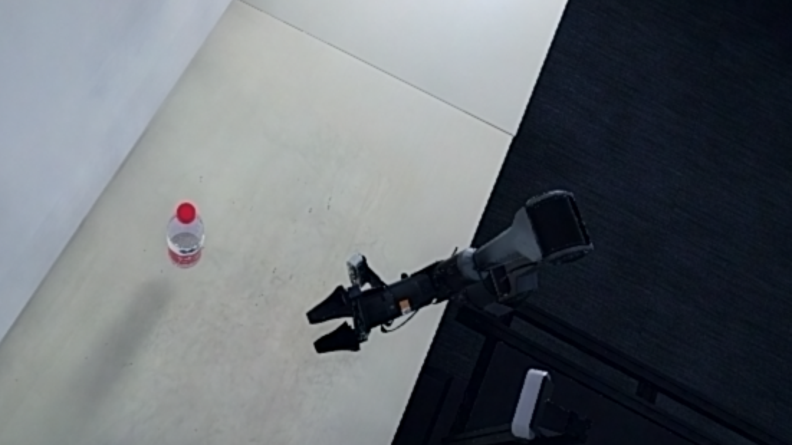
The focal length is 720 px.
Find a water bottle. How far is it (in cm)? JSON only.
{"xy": [180, 256], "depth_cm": 127.3}
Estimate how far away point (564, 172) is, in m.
2.51
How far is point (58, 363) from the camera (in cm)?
124.6
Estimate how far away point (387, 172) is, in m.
1.51
